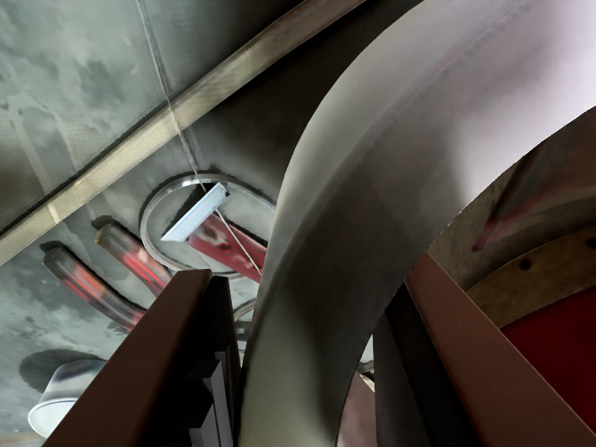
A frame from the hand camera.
From this vantage point, how far off is the thin wooden stick at x=303, y=27? Answer in centimetres.

about 23.8 centimeters

What's farther from the viewpoint: the cutter blade at x=179, y=234 or the spot at pixel x=66, y=115?

the cutter blade at x=179, y=234

Which is nearer to the camera, would you say: the thin ring at x=173, y=264 or the spot at pixel x=185, y=276?

the spot at pixel x=185, y=276

Looking at this photo, is the red handled pliers at x=68, y=270 farther from the camera than the spot at pixel x=159, y=152? Answer yes or no.

yes

Please identify which of the spot at pixel x=566, y=94 and the spot at pixel x=357, y=389 is nearest the camera.

the spot at pixel x=566, y=94

how far away is the spot at pixel x=388, y=8 from the camera in this shot
Answer in centimetres.

about 24.0 centimeters

Tell me the distance from the camera to the spot at pixel x=92, y=201. Answer in centimetres.

about 31.6 centimeters

